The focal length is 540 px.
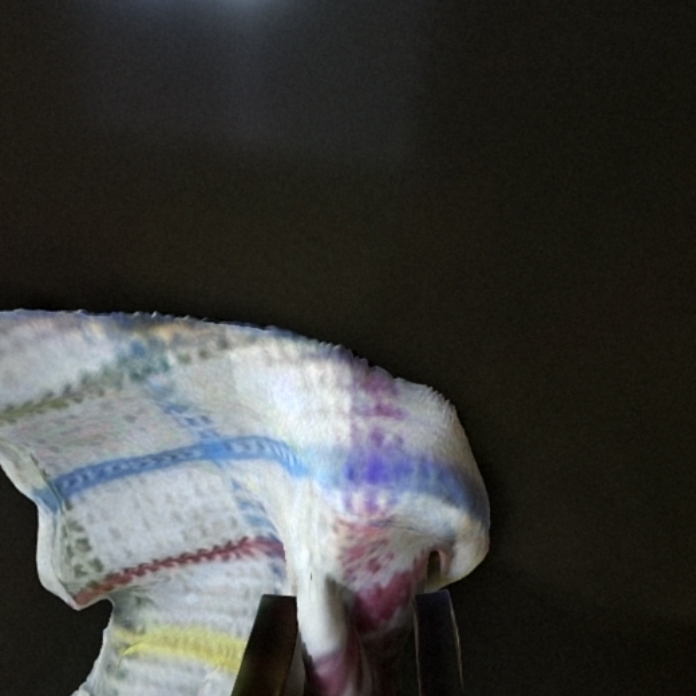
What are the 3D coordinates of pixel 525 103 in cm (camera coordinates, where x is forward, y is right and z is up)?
(8.5, 3.0, 4.1)

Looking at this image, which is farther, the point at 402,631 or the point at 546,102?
the point at 402,631

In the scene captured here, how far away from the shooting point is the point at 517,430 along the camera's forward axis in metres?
0.11

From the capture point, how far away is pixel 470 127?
89 mm

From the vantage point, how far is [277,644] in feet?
0.32

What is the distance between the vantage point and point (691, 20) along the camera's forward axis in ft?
0.25

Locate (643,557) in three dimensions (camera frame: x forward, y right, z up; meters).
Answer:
(0.114, 0.064, -0.045)

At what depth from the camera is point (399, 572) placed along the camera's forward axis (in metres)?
0.11

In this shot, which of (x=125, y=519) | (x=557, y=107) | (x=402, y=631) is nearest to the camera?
(x=557, y=107)

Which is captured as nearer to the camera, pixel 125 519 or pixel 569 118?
pixel 569 118

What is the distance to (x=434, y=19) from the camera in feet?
0.28

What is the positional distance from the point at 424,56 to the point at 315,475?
7.7 centimetres

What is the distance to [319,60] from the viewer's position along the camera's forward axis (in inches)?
3.58

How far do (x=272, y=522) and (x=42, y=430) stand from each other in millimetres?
53

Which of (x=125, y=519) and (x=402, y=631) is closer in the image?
(x=402, y=631)

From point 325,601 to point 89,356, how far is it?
0.215 ft

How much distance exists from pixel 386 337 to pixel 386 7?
5.9 centimetres

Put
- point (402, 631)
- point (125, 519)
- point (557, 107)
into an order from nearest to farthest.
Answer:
point (557, 107) < point (402, 631) < point (125, 519)

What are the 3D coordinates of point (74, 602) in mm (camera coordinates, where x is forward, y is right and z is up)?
(139, -67, -62)

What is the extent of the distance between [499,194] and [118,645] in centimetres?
14.8

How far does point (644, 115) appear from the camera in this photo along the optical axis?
82mm

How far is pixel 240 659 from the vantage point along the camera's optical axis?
13.5 cm

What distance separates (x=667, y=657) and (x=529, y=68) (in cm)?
13.2
